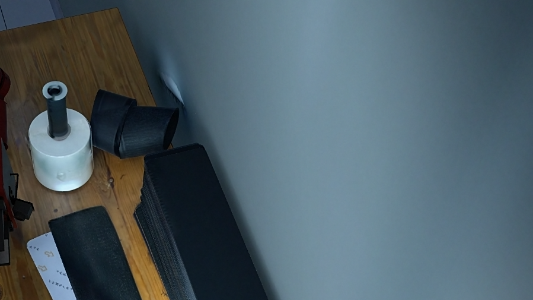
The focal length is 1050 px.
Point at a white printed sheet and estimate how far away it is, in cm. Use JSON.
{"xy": [50, 266], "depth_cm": 176.3}
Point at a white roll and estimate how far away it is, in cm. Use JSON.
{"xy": [66, 160], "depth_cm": 177.0}
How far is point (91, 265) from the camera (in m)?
1.768
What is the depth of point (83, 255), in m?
1.777
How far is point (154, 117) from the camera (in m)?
1.839
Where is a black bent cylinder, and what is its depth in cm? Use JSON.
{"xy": [160, 123], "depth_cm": 184.0}
